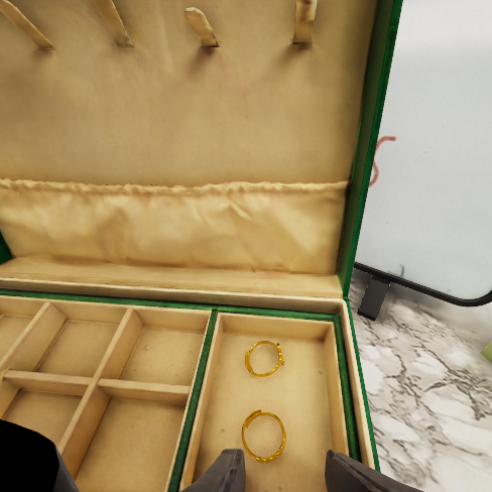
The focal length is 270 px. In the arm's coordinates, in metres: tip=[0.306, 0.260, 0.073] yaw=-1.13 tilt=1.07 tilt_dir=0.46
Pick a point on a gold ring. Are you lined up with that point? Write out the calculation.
Gold ring: at (266, 460)
Where the gripper would land if it went straight down: (282, 459)
Gap right in the picture ~ -0.007 m
Gap up in the picture ~ -0.001 m
Picture right, in the arm's axes = (cos(yaw), sin(yaw)) = (cos(-1.13), sin(-1.13)) = (0.427, -0.904)
Picture up, in the arm's axes = (-sin(yaw), cos(yaw)) = (0.904, 0.427)
Move = gap right * picture right + gap up * picture up = -0.007 * (0.427, -0.904) + (-0.001) * (0.904, 0.427) = (-0.004, 0.006) m
Target = tip + move = (0.306, 0.260) + (-0.004, 0.006) = (0.302, 0.266) m
Distance to move = sqrt((-0.004)**2 + 0.006**2) = 0.007 m
Lined up (within 0.02 m)? 0.007 < 0.02, so yes
